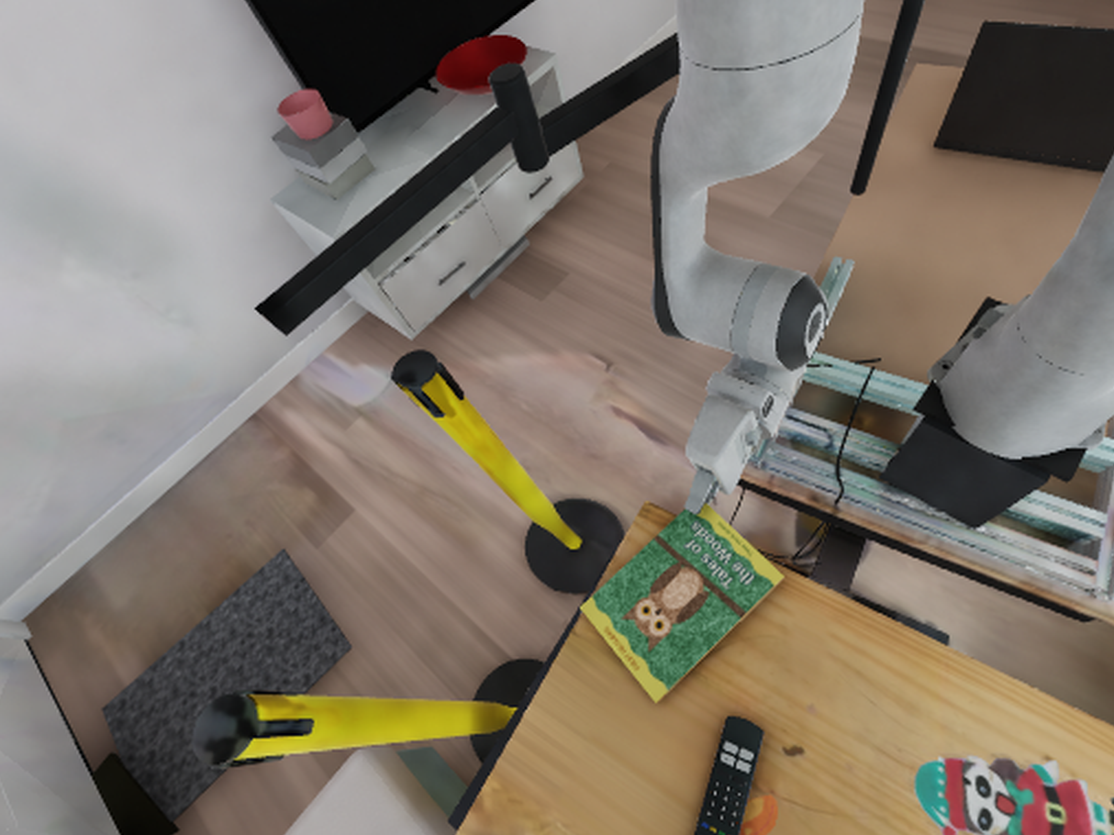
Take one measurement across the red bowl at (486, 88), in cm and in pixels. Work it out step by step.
Actual size ≈ 30.0 cm
Opposite edges: (450, 89), (511, 36)
Apparent size = √((511 − 450)² + (89 − 36)²) = 81 px
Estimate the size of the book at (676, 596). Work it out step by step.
Actual size ≈ 19.1 cm
Opposite edges: (617, 656), (740, 534)
Apparent size = √((740 − 617)² + (656 − 534)²) = 173 px
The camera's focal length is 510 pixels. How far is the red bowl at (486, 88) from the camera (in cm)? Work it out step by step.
Depth = focal length × actual size / apparent size = 510 × 30.0 / 81 = 188.9 cm
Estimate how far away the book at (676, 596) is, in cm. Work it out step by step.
Depth = focal length × actual size / apparent size = 510 × 19.1 / 173 = 56.3 cm
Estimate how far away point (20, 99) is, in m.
1.257
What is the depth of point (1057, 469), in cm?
56.0
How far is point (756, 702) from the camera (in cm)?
51.4
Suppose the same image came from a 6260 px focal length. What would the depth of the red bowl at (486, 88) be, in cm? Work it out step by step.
Depth = focal length × actual size / apparent size = 6260 × 30.0 / 81 = 2318.5 cm
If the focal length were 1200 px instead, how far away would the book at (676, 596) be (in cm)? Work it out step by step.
Depth = focal length × actual size / apparent size = 1200 × 19.1 / 173 = 132.5 cm
